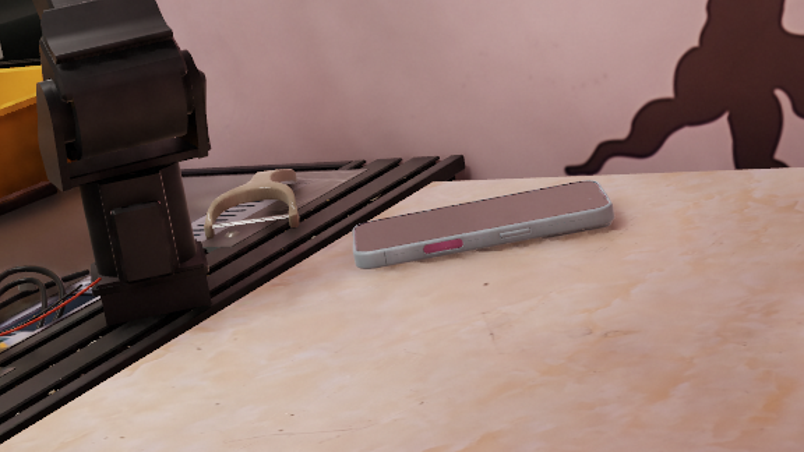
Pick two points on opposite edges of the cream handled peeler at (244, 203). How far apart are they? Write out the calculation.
Physical size ≈ 5.6 cm
Edge pixels: (209, 208), (294, 197)
Size in the image = √((294 − 209)² + (208 − 197)²) = 86 px
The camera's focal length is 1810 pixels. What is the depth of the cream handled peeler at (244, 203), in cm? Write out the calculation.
Distance = focal length × physical size / size in the image = 1810 × 5.6 / 86 = 117.9 cm
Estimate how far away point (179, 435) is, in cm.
80.9
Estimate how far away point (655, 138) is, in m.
1.20
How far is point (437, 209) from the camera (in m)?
1.08
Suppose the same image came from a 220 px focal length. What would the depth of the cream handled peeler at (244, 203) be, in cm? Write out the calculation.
Distance = focal length × physical size / size in the image = 220 × 5.6 / 86 = 14.3 cm
